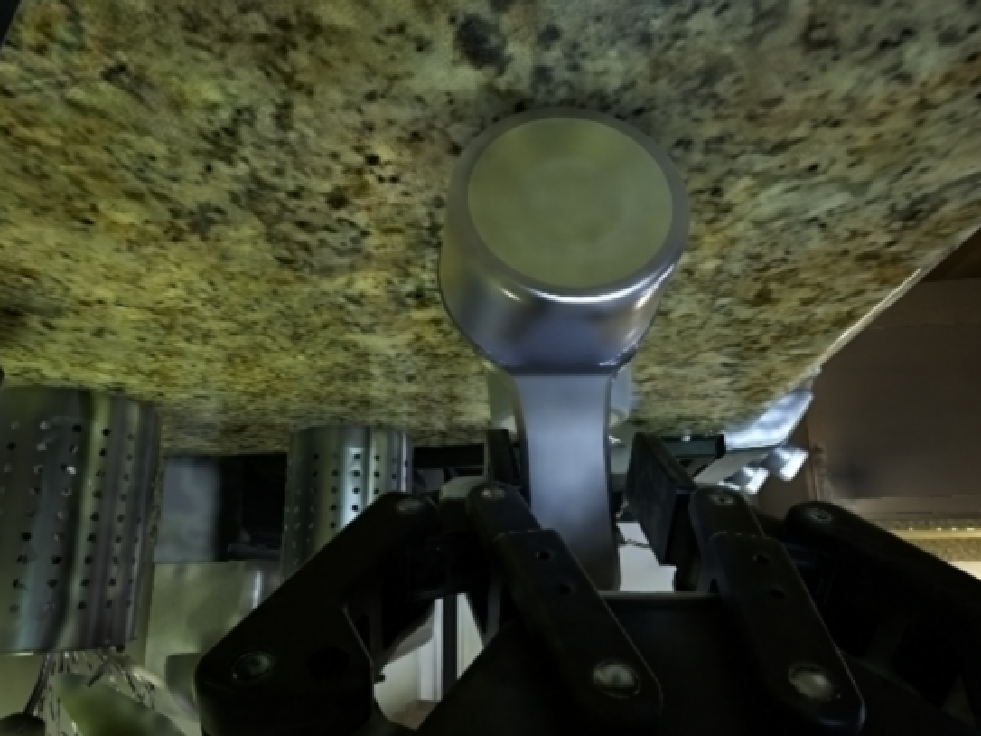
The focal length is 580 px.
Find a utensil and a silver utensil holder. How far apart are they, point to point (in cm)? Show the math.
Utensil: pixel (172, 682), depth ≈ 35.5 cm
Silver utensil holder: pixel (71, 615), depth ≈ 38.6 cm
Difference across the image ≈ 8.9 cm
Depth difference = 38.6 − 35.5 = 3.1 cm
Total distance = √(difference across the image² + depth difference²) = √(8.9² + 3.1²) = 9.4 cm
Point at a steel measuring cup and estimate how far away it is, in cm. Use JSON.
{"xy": [533, 270], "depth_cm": 14.7}
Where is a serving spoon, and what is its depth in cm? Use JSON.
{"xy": [116, 729], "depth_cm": 36.1}
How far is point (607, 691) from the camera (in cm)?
7.0
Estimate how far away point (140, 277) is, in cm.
26.1
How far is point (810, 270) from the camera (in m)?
0.26
